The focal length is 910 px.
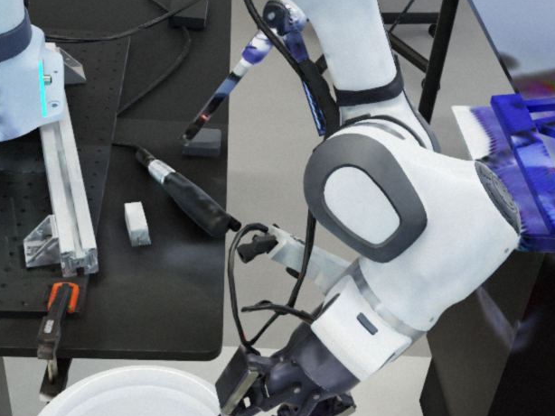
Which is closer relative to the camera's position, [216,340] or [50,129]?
[216,340]

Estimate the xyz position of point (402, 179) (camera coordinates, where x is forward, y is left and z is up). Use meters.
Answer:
(0.725, -0.101, 0.023)

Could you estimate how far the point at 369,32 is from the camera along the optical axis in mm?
813

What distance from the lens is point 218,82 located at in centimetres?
140.8

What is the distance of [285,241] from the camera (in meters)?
0.816

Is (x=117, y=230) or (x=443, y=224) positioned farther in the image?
(x=117, y=230)

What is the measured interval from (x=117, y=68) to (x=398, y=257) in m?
0.774

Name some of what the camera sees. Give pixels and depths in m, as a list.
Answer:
- black cylindrical handle (209, 209): 1.121 m
- white charger (134, 215): 1.116 m

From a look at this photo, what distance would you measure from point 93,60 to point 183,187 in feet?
1.173

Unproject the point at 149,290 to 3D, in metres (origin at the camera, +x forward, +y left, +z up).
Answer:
(1.062, 0.147, -0.095)

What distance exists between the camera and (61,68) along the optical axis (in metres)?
1.263

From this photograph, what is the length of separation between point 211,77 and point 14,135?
1.211ft

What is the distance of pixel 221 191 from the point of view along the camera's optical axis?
120.7 centimetres

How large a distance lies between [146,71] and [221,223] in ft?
1.316

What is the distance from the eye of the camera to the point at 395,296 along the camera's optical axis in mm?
751

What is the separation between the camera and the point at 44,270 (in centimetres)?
105.4

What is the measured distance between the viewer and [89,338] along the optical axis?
3.280 ft

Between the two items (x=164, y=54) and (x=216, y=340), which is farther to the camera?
(x=164, y=54)
